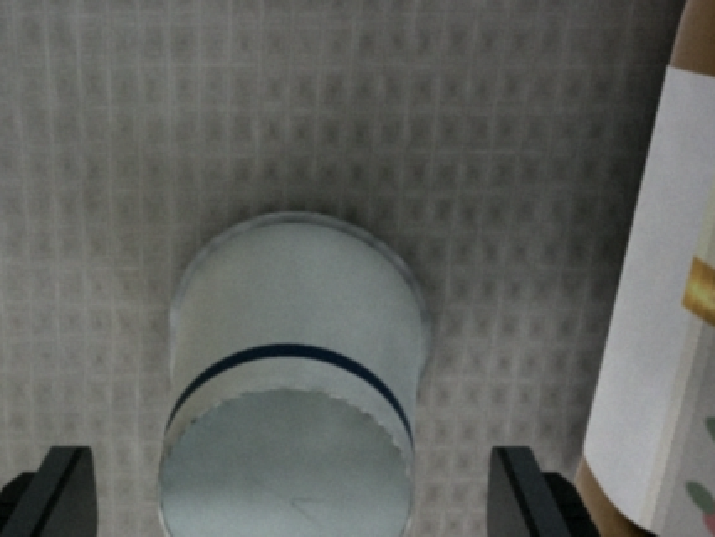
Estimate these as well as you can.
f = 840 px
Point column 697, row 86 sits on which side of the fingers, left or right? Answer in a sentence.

From the hand's current position, point column 697, row 86 is to the right.

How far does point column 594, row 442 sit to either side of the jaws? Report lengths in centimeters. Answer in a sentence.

The left/right gap between the gripper fingers and point column 594, row 442 measures 8.0 cm right.

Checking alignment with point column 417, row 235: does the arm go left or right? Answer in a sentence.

To bring the tool in line with point column 417, row 235, nudge it right.

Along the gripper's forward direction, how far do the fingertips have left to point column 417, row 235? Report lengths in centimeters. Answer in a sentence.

The forward distance from the fingertips along the tool axis to point column 417, row 235 is 7.5 cm.

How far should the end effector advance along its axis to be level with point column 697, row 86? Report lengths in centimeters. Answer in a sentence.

Looking down the gripper's axis, the fingertips are behind point column 697, row 86 by 3.9 cm.

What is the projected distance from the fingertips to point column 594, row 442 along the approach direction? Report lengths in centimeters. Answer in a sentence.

The gripper's remaining advance to be level with point column 594, row 442 is 5.0 cm.

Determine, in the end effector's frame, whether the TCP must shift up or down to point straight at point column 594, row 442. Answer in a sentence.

In the gripper's own frame, pointing straight at point column 594, row 442 requires the gripper to move down.

